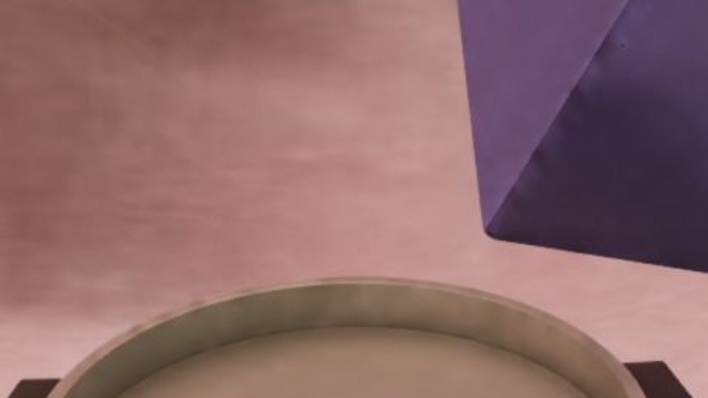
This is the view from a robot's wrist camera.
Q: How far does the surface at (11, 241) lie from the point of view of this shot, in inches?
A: 10.4 inches
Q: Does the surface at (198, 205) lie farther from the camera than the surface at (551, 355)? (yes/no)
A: yes
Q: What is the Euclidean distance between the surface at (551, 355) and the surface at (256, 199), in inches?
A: 5.1 inches
